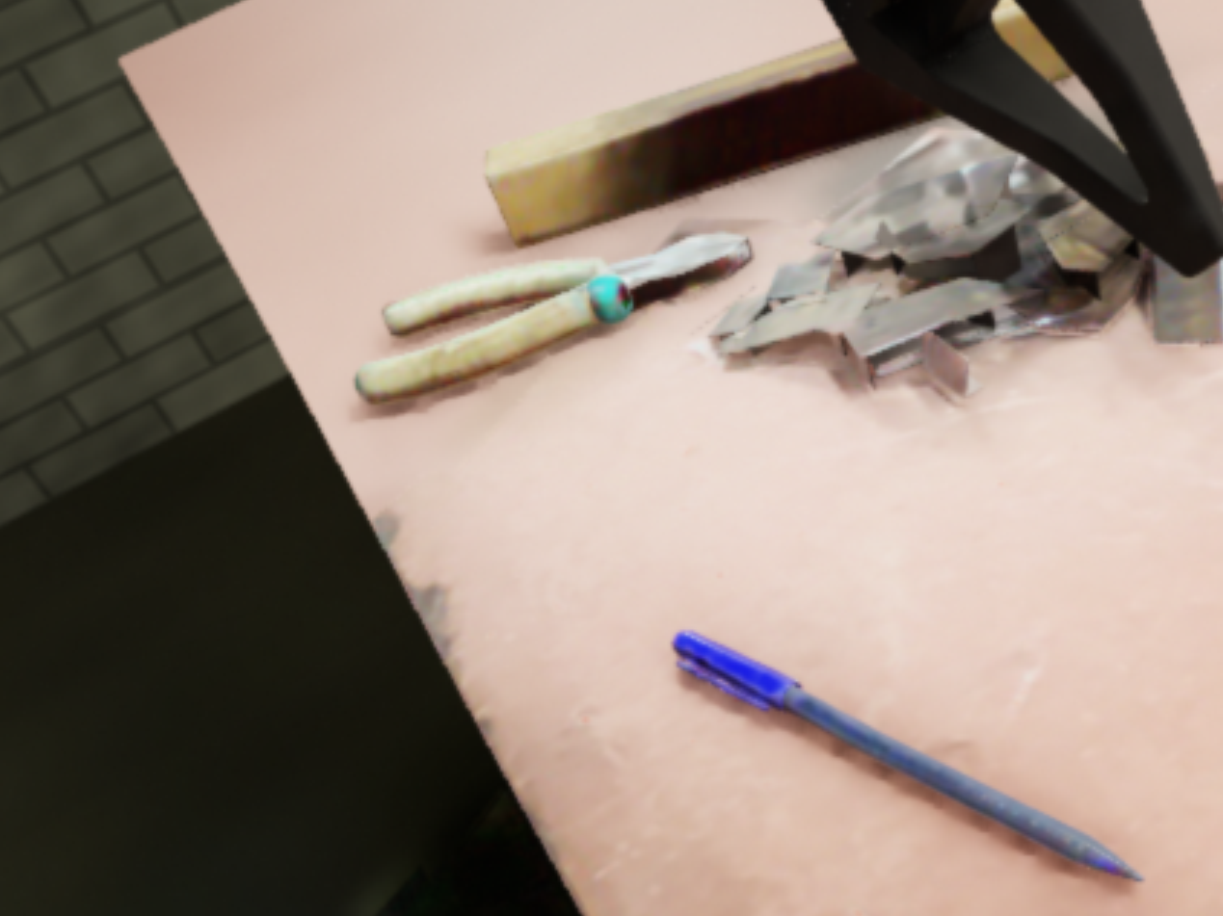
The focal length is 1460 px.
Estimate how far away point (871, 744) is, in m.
0.385
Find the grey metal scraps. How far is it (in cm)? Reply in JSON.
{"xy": [949, 200], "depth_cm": 53.8}
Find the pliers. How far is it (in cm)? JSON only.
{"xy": [602, 293], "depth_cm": 57.0}
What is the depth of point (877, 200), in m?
0.560
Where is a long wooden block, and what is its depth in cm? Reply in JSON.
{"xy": [808, 93], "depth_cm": 61.9}
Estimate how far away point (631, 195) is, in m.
0.638
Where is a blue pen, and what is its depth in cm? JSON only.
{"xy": [808, 706], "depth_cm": 39.9}
